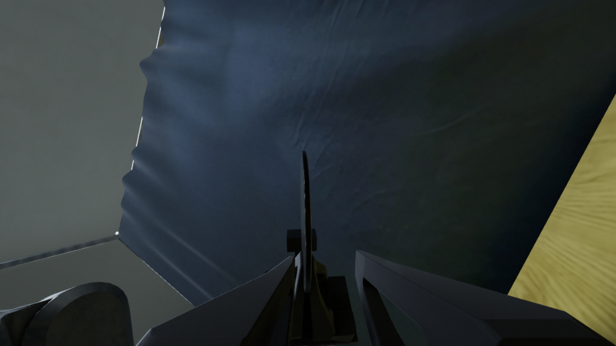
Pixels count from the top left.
- How far is the black coaster located at (305, 222) from me, looking through this camera?
- 120 mm
- How far is pixel (93, 241) from me, looking through this camera?
- 676 mm
- How far is pixel (548, 238) from me, looking through this camera?
- 252 mm
